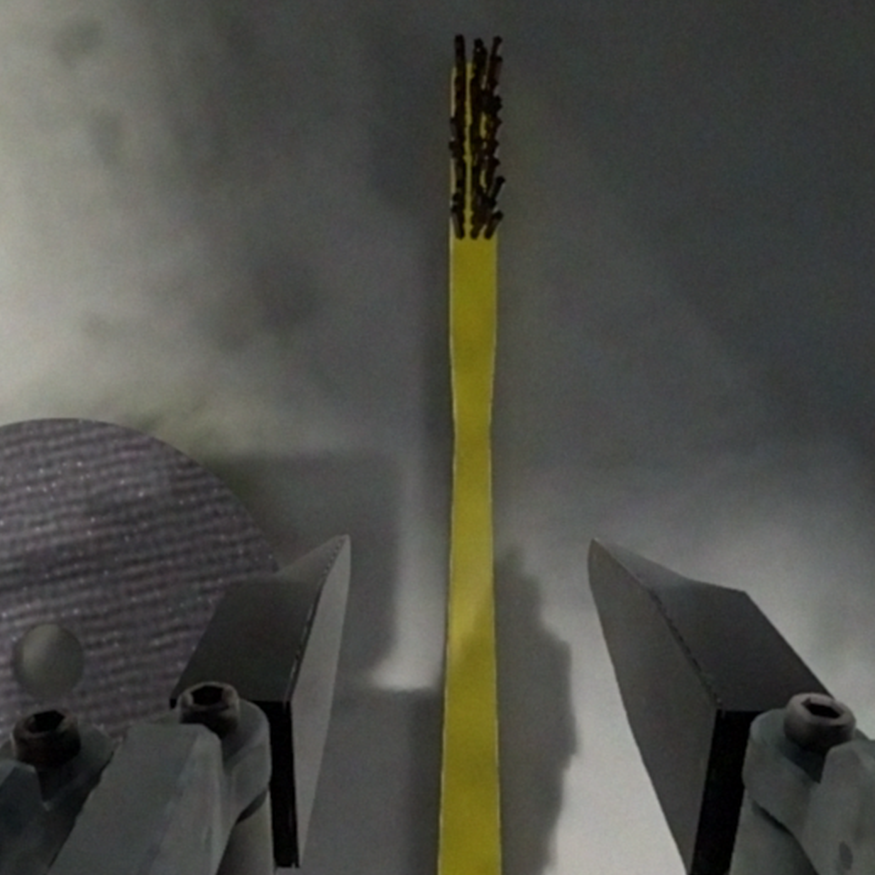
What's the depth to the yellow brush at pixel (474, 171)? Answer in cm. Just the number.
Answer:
16.9
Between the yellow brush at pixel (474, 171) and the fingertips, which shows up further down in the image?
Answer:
the fingertips
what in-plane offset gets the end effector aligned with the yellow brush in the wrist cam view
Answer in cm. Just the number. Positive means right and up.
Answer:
(0.2, 6.2)
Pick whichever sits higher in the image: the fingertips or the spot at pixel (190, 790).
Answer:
the fingertips
